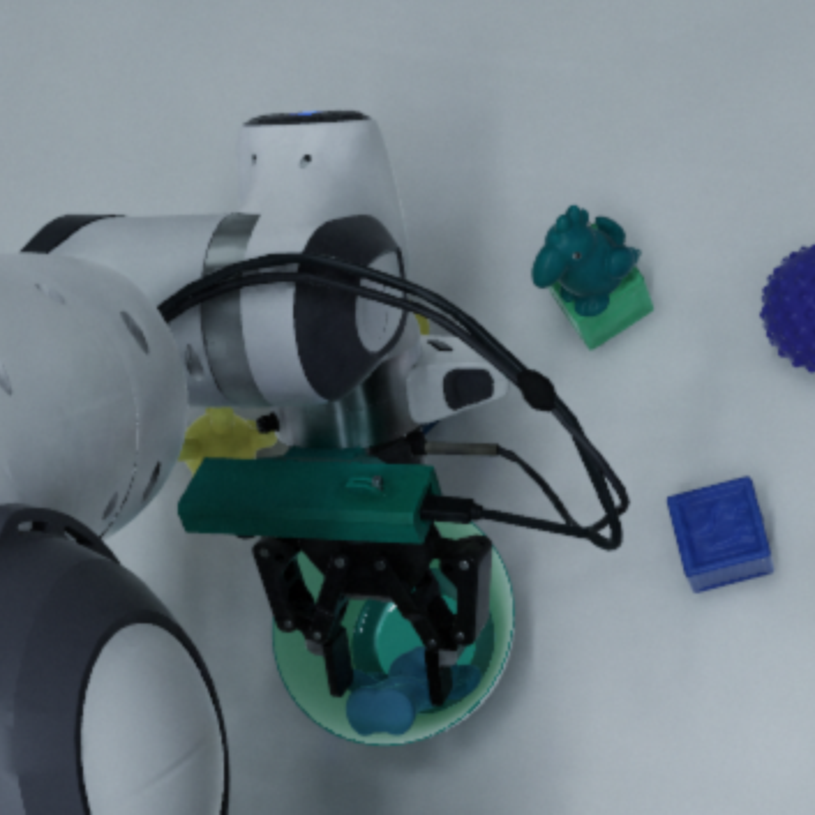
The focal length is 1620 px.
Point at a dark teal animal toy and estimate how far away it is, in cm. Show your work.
Position in the image: (585, 268)
Opposite edges: (561, 293), (610, 219)
Size in pixels = sqrt((610 - 561)^2 + (293 - 219)^2) = 89 px
Physical size ≈ 6.1 cm
Depth = focal length * physical size / size in pixels = 1620 * 6.1 / 89 = 111.0 cm
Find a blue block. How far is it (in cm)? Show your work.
Position in the image: (716, 527)
Opposite edges: (679, 545), (764, 523)
Size in pixels = sqrt((764 - 679)^2 + (545 - 523)^2) = 88 px
Physical size ≈ 5.4 cm
Depth = focal length * physical size / size in pixels = 1620 * 5.4 / 88 = 99.4 cm
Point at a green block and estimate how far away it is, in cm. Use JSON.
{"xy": [624, 305], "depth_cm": 108.4}
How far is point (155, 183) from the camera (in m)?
1.209
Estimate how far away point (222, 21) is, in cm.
125.1
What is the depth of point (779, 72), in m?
1.167
